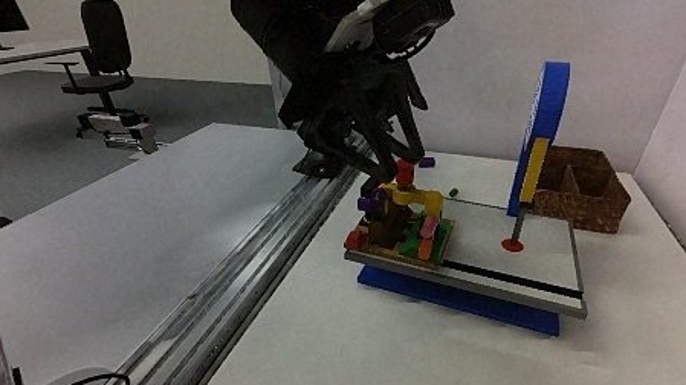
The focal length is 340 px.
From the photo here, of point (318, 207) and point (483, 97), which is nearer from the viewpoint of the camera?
point (318, 207)

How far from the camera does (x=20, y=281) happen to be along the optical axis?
626 millimetres

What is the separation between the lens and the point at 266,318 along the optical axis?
1.735ft

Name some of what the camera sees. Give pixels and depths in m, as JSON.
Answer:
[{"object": "dark brown block", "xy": [398, 220], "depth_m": 0.559}, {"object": "yellow bracket", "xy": [431, 210], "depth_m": 0.471}]

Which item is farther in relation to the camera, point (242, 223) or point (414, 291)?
point (242, 223)

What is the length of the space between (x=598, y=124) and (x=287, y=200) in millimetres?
826

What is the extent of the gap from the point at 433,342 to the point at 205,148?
900mm

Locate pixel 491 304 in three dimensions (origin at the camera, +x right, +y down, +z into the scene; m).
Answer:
(0.232, 0.175, 0.496)

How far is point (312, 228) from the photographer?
2.478 ft

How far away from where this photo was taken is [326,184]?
863mm

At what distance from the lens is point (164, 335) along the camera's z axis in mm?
513

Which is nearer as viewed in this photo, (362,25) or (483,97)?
(362,25)

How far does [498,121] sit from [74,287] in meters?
1.004

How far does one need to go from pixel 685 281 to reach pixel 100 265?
1021 mm

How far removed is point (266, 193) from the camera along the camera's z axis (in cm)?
84.0

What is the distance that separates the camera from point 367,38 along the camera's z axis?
0.288 meters

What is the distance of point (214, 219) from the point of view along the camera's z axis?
0.756 metres

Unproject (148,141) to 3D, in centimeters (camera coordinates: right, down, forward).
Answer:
(-57.7, -15.0, 111.5)
